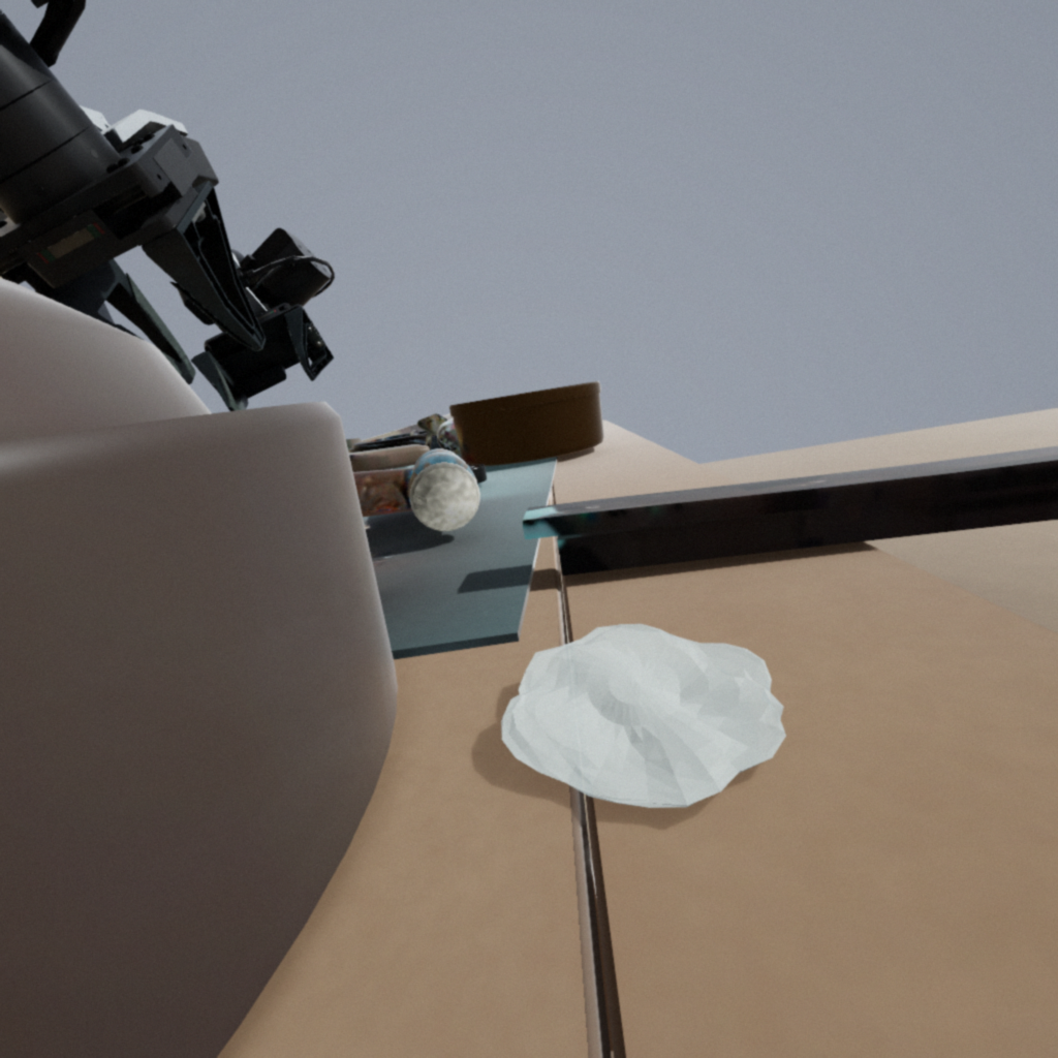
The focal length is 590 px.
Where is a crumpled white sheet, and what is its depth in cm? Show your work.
Location: (573, 725)
Edges: (518, 687), (777, 748)
Span in pixels = sqrt((777 - 518)**2 + (748 - 687)**2) = 266 px
Actual span ~ 4.0 cm
Depth = focal length * actual span / span in pixels = 590 * 4.0 / 266 = 8.9 cm
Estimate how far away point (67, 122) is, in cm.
25.2
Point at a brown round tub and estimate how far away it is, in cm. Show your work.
Location: (516, 427)
Edges: (457, 438), (602, 414)
Span in pixels = sqrt((602 - 457)**2 + (438 - 414)**2) = 147 px
Actual span ~ 10.7 cm
Depth = focal length * actual span / span in pixels = 590 * 10.7 / 147 = 42.9 cm
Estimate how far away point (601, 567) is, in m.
0.158
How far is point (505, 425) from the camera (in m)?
0.402
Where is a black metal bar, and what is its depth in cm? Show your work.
Location: (592, 549)
Edges: (789, 478), (797, 548)
Span in pixels = sqrt((797 - 789)**2 + (548 - 478)**2) = 70 px
Actual span ~ 1.9 cm
Depth = focal length * actual span / span in pixels = 590 * 1.9 / 70 = 16.0 cm
